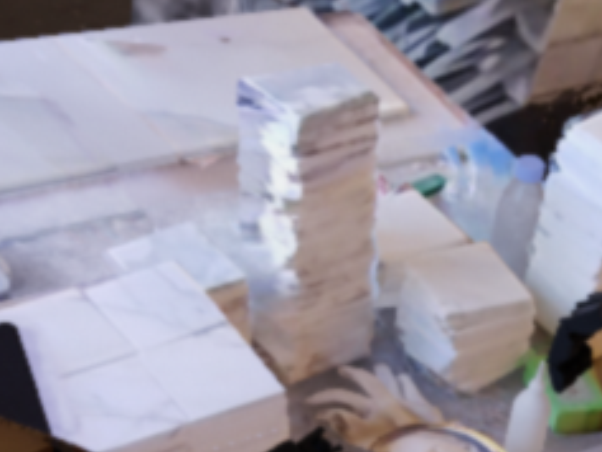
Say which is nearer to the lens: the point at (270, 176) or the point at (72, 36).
The point at (270, 176).
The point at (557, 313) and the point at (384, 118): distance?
1.4 ft.
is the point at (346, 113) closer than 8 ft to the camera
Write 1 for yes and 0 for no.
1
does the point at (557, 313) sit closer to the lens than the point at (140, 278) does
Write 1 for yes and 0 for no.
0
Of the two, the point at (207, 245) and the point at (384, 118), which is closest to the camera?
The point at (207, 245).
